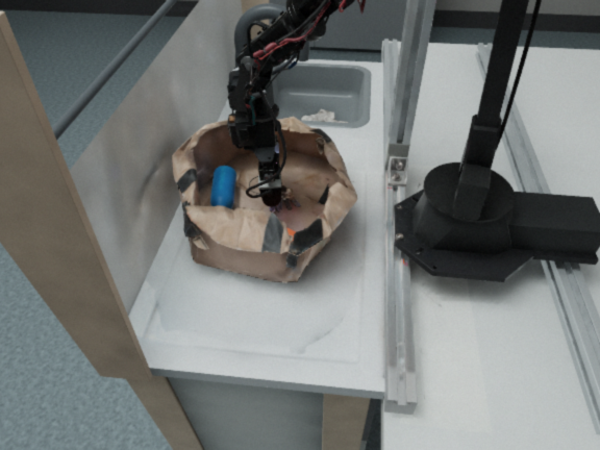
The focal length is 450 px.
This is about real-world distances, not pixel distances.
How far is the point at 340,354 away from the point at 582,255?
0.311 m

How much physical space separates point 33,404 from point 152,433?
0.343m

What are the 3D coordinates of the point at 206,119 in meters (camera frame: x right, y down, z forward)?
(-0.154, -0.175, 0.746)

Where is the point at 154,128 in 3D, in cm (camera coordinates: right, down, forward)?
(-17.8, -11.8, 55.6)

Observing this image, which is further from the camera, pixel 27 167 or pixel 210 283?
pixel 210 283

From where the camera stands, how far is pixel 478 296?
549 millimetres

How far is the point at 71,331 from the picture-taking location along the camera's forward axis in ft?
1.397

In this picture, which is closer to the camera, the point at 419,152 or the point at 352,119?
the point at 419,152

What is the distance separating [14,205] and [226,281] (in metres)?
0.284

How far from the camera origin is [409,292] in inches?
20.45

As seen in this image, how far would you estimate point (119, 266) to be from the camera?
495 millimetres

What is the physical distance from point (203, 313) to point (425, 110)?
570 millimetres

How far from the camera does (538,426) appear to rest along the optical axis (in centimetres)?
44.0

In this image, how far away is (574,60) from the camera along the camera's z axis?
3.195 ft

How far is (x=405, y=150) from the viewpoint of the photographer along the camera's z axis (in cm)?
64.6

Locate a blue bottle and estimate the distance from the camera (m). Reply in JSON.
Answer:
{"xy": [224, 198], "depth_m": 0.616}

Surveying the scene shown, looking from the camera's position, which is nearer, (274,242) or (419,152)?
(274,242)

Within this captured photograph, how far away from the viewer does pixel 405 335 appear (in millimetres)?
480
